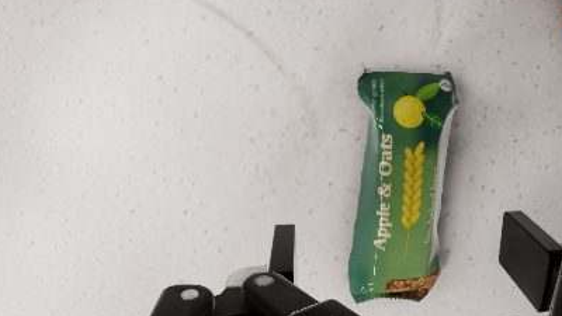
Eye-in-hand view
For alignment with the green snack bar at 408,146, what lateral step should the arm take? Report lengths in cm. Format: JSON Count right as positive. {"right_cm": 1.6}
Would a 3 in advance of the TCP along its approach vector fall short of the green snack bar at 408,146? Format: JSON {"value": false}
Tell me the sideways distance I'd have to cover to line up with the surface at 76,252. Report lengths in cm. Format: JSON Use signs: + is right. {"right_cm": -17.5}
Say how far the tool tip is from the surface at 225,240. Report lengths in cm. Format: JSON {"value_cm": 12.3}
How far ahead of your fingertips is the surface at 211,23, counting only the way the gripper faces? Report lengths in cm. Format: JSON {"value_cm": 8.4}
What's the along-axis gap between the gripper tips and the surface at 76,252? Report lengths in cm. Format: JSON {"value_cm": 8.6}
